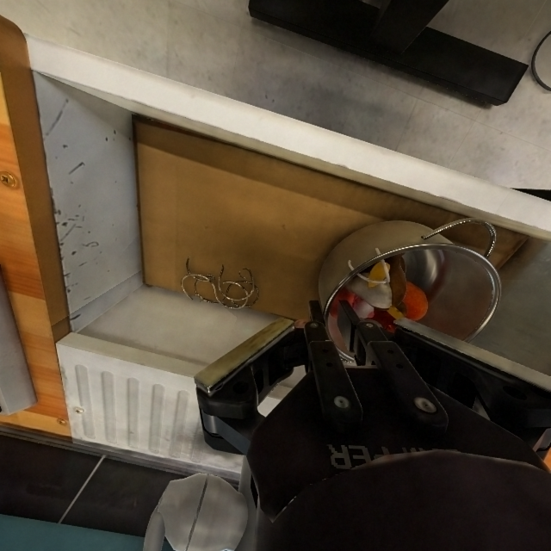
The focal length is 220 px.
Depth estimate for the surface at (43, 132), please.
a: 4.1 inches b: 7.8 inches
a: 4.1 inches
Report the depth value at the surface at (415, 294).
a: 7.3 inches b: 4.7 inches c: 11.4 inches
a: 7.3 inches
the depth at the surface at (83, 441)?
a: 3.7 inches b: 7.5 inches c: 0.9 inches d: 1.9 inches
b: 7.5 inches
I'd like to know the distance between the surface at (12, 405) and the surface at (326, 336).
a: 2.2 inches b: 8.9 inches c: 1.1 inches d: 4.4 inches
b: 8.9 inches
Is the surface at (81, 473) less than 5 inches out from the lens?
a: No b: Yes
a: No
